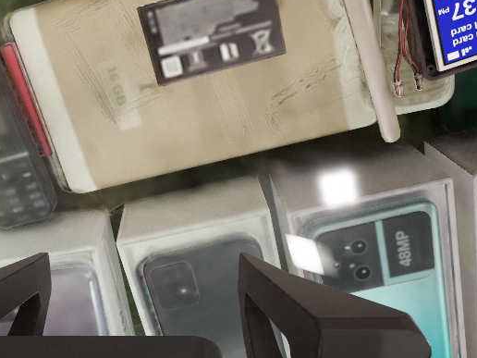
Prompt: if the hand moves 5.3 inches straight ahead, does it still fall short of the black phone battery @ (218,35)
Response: no

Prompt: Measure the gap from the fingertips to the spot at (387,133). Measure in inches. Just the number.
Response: 4.8

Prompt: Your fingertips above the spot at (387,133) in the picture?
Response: no

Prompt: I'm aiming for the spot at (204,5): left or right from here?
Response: right

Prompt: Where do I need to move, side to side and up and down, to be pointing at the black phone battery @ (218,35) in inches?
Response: 1.1 right, 2.7 up

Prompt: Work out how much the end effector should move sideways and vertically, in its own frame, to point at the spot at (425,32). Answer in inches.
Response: 4.3 right, 2.7 up

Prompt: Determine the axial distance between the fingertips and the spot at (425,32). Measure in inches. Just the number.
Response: 2.4

